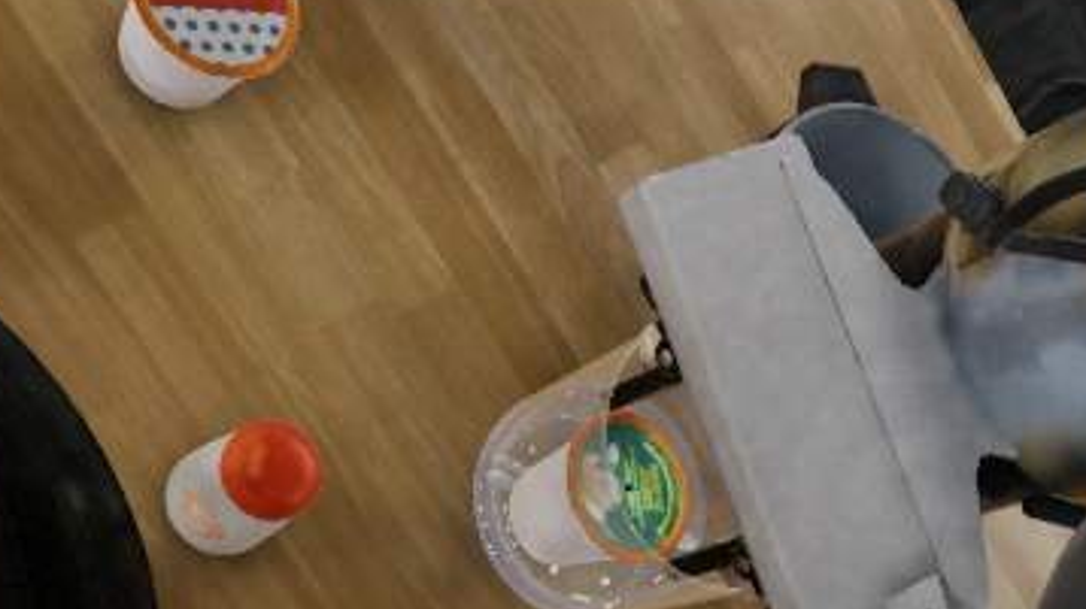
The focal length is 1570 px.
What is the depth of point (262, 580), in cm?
49.3
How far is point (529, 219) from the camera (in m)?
0.574
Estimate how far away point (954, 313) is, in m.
0.339
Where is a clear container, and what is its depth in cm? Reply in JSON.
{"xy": [541, 510], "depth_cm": 49.7}
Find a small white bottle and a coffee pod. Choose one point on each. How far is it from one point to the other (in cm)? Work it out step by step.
Small white bottle: at (201, 489), depth ≈ 45.5 cm
Coffee pod: at (207, 25), depth ≈ 46.7 cm
Difference across the image ≈ 13.8 cm
Depth difference = 46.7 − 45.5 = 1.2 cm
Distance = √(difference across the image² + depth difference²) = √(13.8² + 1.2²) = 13.9 cm
